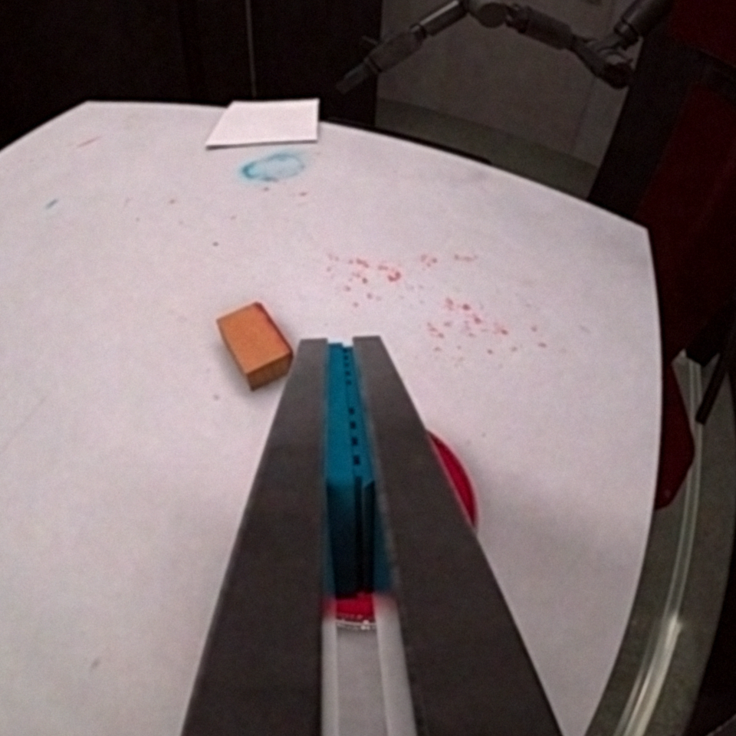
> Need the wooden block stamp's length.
about 0.037 meters
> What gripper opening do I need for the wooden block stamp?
about 0.024 meters
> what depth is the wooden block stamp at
about 0.173 meters
